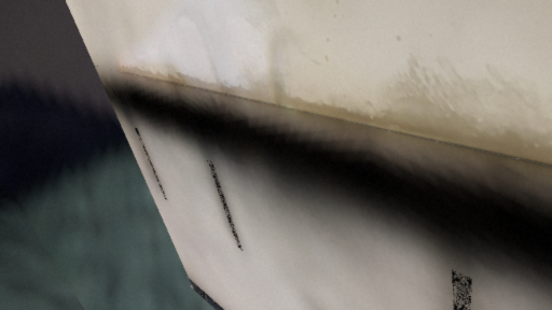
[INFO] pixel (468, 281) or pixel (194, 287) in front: pixel (468, 281)
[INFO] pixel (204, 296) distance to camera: 74.1 inches
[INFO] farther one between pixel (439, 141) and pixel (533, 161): pixel (439, 141)
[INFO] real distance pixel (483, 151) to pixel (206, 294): 62.3 inches
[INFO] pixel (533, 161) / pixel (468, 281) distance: 9.2 inches
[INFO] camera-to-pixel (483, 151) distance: 18.9 inches
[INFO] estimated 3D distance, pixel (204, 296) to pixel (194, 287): 3.4 inches
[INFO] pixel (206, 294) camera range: 72.1 inches
